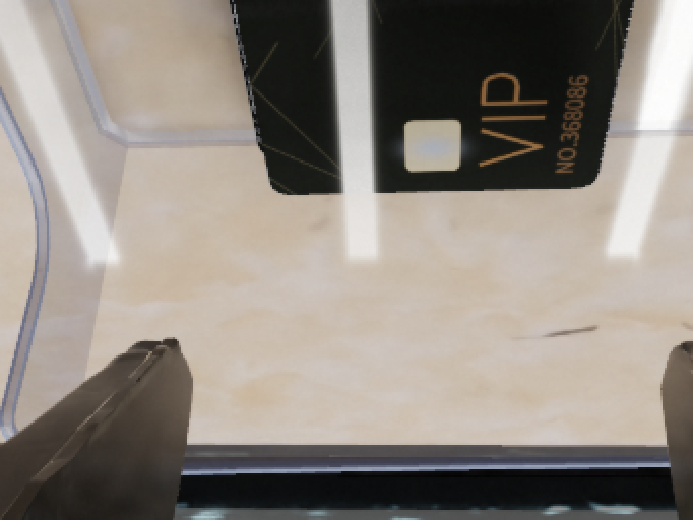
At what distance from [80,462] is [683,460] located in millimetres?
76

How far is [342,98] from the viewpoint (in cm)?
16.0

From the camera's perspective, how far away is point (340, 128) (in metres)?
0.166

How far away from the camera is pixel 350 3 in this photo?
145 millimetres

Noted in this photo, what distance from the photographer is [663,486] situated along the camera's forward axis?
0.320m

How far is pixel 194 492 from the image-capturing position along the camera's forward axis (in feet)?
1.065

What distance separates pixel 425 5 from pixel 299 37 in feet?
0.060

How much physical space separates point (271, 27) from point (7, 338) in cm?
13.2

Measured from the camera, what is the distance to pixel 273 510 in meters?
0.322

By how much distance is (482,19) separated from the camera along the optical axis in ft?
0.483

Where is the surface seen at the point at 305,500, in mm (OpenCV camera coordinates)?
(-12, 73, 322)

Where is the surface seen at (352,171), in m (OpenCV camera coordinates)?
(0.001, -0.014, 0.174)

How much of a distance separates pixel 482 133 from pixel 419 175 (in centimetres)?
1.4

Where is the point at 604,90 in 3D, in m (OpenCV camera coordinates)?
(0.038, -0.025, 0.157)

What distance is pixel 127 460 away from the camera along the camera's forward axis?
0.395ft

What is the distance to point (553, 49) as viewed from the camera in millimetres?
151
